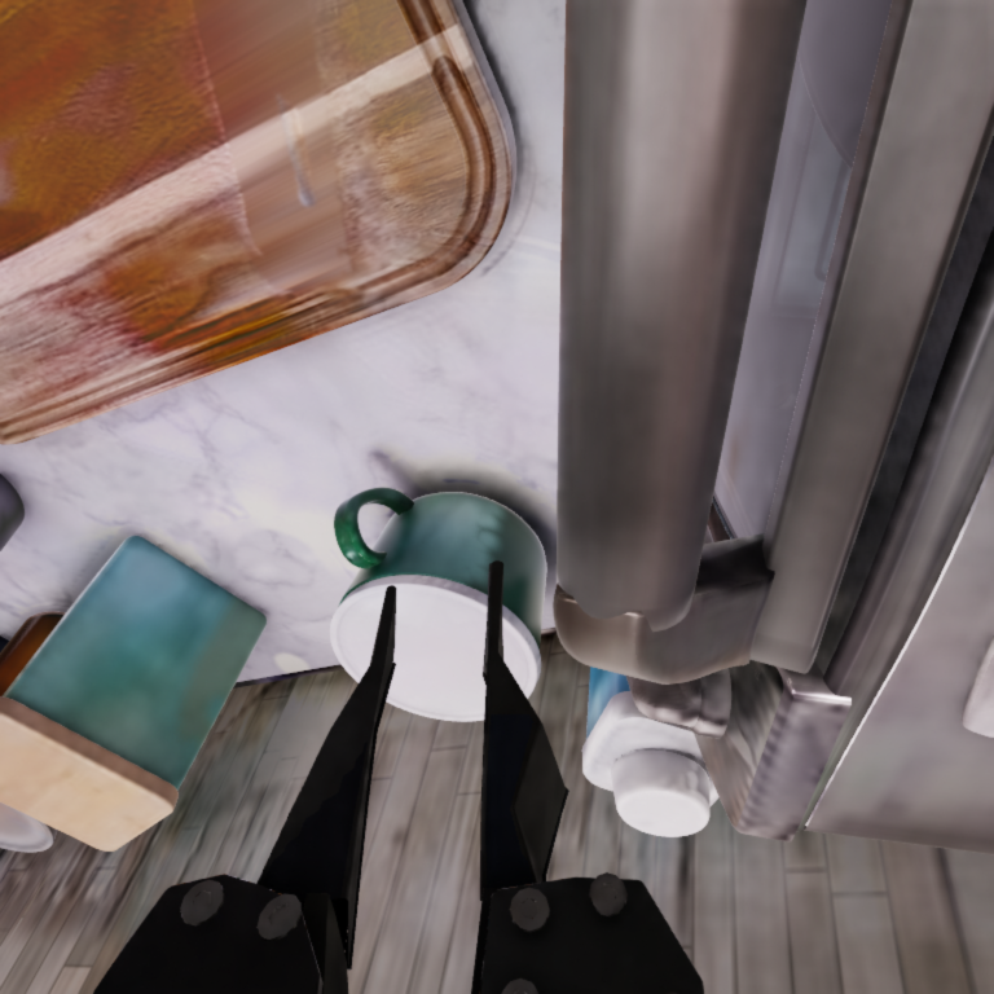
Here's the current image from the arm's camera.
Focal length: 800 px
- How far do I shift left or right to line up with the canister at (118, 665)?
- Left by 21.8 cm
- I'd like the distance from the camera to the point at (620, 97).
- About 10.1 cm
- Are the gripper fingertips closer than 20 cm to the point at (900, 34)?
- Yes
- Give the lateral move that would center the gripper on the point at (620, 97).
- Right by 2.5 cm
